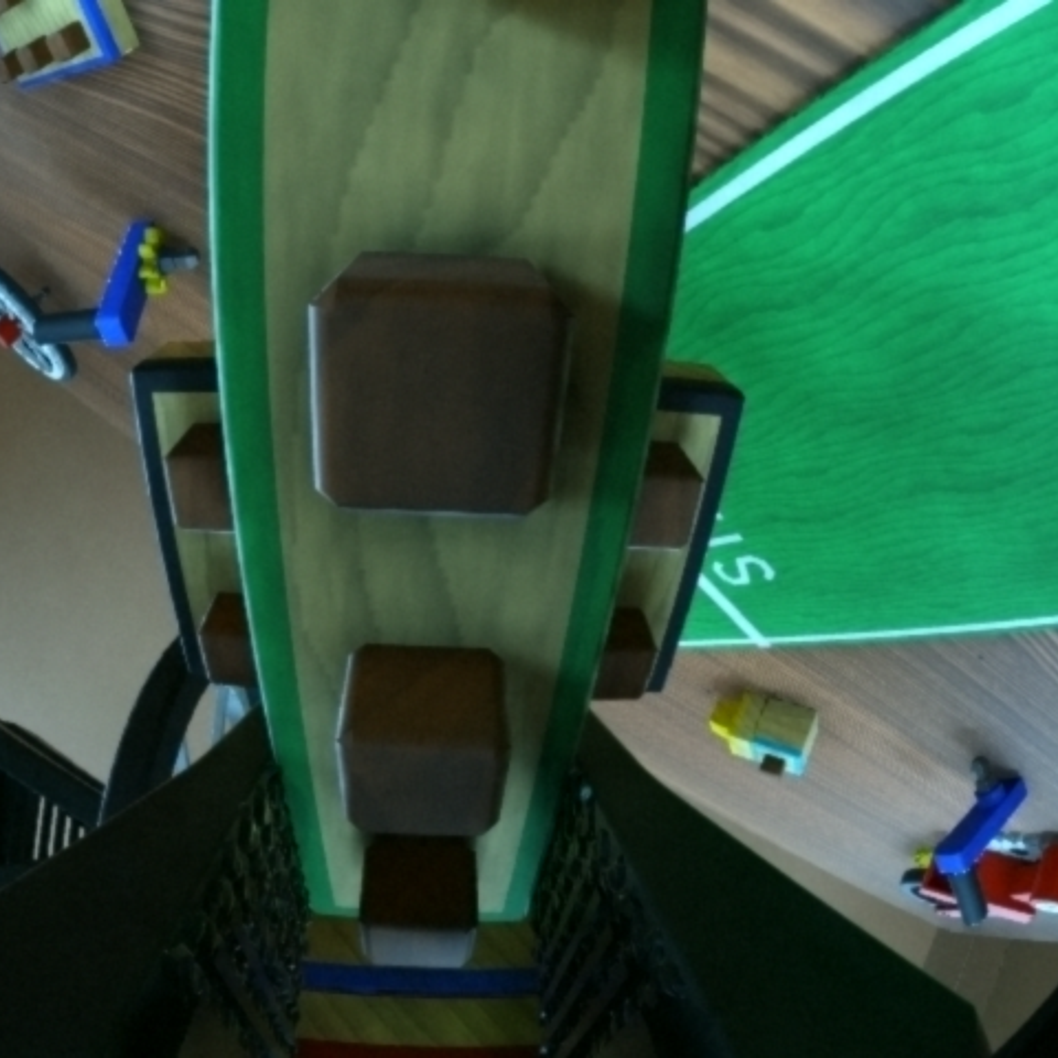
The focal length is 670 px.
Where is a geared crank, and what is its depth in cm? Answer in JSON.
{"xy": [115, 318], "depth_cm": 26.9}
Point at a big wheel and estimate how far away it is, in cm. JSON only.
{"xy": [5, 322], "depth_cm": 44.1}
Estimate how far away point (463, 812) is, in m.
0.05
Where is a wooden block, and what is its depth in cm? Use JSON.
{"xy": [514, 395], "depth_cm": 3.3}
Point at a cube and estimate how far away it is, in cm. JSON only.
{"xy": [779, 732], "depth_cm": 33.9}
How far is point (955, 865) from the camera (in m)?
0.24
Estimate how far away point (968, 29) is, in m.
0.07
